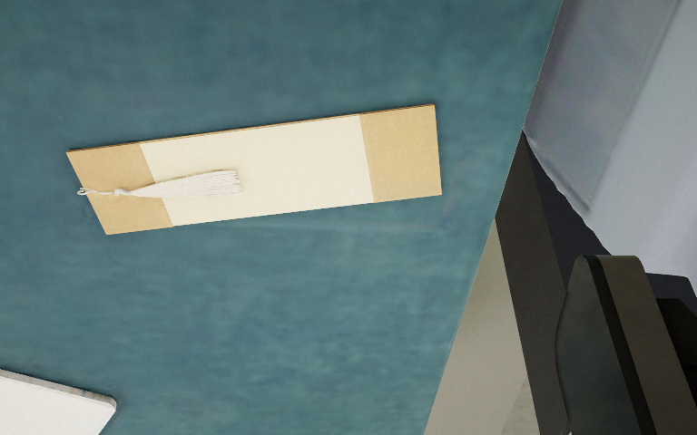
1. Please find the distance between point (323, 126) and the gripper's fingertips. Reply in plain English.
The gap is 0.337 m.
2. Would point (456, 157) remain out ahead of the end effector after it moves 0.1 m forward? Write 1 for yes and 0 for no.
1
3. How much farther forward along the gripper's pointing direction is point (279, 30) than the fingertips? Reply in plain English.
0.283 m or so.
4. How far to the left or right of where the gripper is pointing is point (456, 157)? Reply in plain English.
From here, 0.076 m right.
